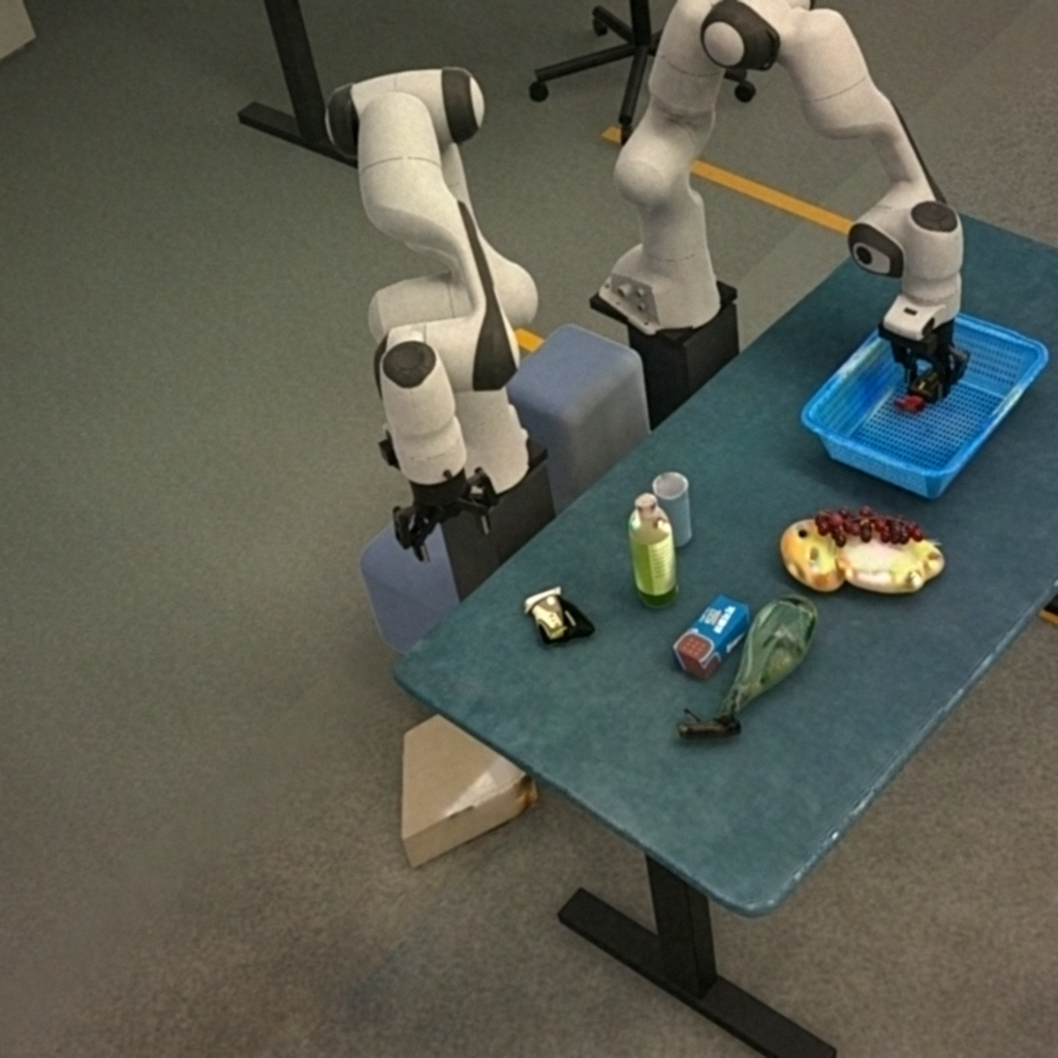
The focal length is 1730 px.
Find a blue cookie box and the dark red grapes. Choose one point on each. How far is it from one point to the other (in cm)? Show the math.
Blue cookie box: pixel (703, 649), depth ≈ 248.9 cm
Dark red grapes: pixel (895, 529), depth ≈ 251.0 cm
Gap in the image plane ≈ 33.0 cm
Depth gap = 251.0 - 248.9 = 2.1 cm
Straight-line distance = √(gap in the image plane² + depth gap²) = √(33.0² + 2.1²) = 33.1 cm
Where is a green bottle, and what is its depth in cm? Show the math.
Pixel: (646, 550)
Edges: (633, 560), (674, 554)
Span in pixels = √((674 - 633)² + (560 - 554)²) = 41 px
Physical span ≈ 6.1 cm
Distance from the camera = focal length × physical span / span in pixels = 1730 × 6.1 / 41 = 257.4 cm
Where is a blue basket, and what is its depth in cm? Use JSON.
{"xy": [811, 418], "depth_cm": 269.4}
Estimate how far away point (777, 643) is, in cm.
243.9
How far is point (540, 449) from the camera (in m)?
2.857
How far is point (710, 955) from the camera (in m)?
2.851
